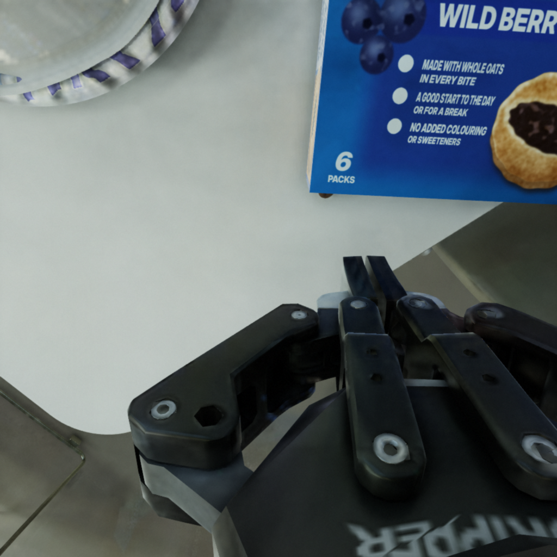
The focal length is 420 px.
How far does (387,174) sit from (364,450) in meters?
0.126

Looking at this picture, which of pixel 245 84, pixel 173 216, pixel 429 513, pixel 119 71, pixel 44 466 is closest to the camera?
pixel 429 513

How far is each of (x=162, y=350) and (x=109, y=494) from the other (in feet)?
4.772

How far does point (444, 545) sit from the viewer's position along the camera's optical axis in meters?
0.062

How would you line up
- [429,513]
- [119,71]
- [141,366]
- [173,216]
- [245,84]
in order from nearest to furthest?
[429,513] < [119,71] < [245,84] < [173,216] < [141,366]

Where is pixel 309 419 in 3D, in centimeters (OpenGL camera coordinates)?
(0.7, -3.0, -8.9)

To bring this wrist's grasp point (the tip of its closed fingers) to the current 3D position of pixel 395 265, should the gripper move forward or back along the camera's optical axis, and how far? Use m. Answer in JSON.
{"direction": "forward", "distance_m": 0.061}

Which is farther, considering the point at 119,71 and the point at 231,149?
the point at 231,149

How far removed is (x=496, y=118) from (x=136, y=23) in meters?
0.138

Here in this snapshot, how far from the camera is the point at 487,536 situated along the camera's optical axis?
63 mm

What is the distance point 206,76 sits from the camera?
0.188 meters

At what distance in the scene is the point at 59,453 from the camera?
1333 millimetres

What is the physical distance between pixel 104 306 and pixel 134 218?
57mm

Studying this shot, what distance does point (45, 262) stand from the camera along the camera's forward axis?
0.739 ft

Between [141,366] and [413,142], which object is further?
[141,366]

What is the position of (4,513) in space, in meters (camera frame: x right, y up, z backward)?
(-0.955, -0.820, -1.452)

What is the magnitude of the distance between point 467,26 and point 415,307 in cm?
10.3

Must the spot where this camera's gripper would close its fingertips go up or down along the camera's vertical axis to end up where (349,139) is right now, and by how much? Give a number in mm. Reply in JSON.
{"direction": "up", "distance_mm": 55}

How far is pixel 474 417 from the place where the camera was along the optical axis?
81 millimetres

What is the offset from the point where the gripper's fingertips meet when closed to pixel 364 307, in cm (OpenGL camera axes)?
(-0.8, -0.8, 4.7)

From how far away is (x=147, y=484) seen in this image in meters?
0.089

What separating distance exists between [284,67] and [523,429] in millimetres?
171

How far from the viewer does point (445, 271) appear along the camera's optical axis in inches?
42.60

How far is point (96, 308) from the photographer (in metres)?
0.238

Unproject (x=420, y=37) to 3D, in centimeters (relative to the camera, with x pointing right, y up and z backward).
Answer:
(5.0, 8.6, -14.8)

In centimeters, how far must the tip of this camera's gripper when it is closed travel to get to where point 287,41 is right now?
10.9

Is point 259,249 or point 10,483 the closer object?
point 259,249
